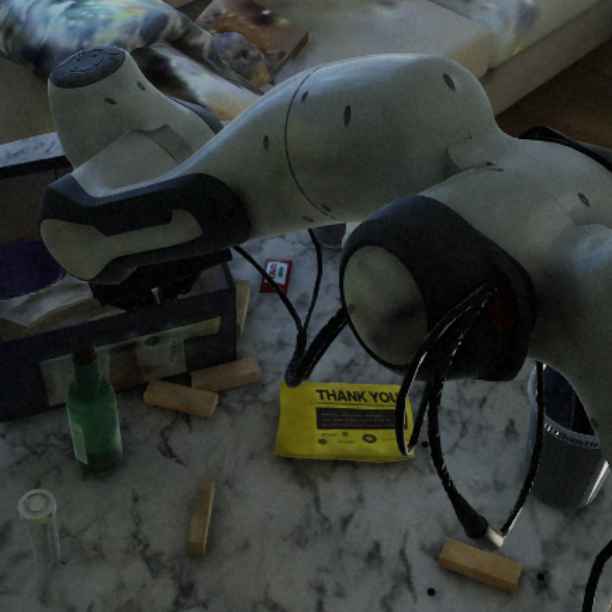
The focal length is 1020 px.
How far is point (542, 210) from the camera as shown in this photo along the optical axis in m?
0.56

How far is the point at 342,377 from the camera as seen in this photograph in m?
1.16

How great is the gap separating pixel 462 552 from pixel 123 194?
1.568 ft

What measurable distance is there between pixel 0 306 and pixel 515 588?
635mm

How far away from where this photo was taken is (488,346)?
530 millimetres

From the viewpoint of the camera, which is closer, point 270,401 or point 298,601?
point 298,601

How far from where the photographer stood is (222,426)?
110.1 cm

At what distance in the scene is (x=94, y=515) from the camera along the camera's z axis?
101.6 cm

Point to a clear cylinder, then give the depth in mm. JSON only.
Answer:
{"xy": [40, 543], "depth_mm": 943}

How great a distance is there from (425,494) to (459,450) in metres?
0.07

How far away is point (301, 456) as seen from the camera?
1.06 metres

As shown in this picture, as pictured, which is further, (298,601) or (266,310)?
(266,310)

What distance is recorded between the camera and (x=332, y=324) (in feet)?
2.65

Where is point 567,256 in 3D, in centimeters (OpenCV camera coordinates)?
(13.8, -2.6, 53.6)

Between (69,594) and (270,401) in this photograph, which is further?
(270,401)

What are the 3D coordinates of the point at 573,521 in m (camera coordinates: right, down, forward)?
(0.269, 0.217, 1.031)

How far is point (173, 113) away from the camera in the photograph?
87.6 centimetres

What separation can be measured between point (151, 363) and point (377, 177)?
1.836 ft
